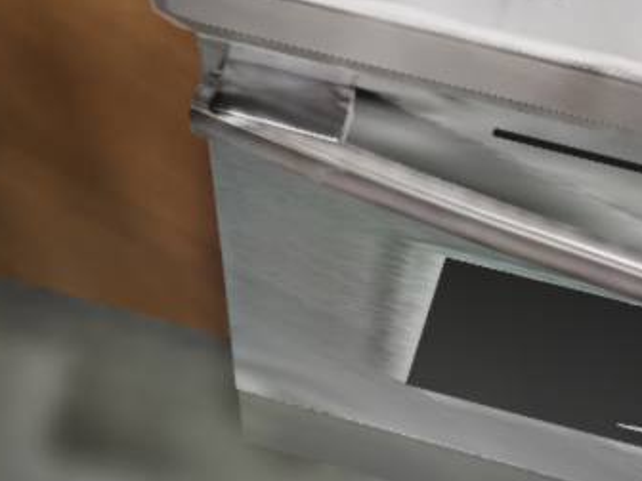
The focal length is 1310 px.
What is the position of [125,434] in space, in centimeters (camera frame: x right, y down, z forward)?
(-19.4, 19.2, 130.6)

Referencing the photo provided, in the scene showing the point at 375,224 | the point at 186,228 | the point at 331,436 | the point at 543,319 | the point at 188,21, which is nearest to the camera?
the point at 188,21

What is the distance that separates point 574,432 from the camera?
935 mm

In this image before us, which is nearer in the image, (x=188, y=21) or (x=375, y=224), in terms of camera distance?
(x=188, y=21)

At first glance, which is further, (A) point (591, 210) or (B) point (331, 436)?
(B) point (331, 436)

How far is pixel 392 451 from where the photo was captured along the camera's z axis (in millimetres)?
1119

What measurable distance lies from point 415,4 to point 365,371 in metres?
0.523

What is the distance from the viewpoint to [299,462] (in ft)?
4.266

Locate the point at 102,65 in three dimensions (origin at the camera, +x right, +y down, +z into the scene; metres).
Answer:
(-0.132, -0.105, 0.789)

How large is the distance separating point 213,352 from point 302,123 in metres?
0.809

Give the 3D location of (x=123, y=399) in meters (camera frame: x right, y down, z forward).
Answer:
(-0.198, 0.160, 1.319)

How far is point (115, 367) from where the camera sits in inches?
52.44

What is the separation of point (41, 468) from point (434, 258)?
2.299 feet

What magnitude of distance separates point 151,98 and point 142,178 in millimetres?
129

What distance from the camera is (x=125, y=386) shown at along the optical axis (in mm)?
1325

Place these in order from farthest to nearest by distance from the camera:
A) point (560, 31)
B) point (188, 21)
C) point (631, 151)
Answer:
point (631, 151) > point (188, 21) > point (560, 31)

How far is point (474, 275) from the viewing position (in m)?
0.719

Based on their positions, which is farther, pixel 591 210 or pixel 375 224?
pixel 375 224

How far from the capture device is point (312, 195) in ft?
2.225

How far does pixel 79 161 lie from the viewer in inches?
36.68

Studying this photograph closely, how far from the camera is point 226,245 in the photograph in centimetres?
77.8

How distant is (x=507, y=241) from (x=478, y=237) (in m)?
0.013

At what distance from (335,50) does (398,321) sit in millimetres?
380
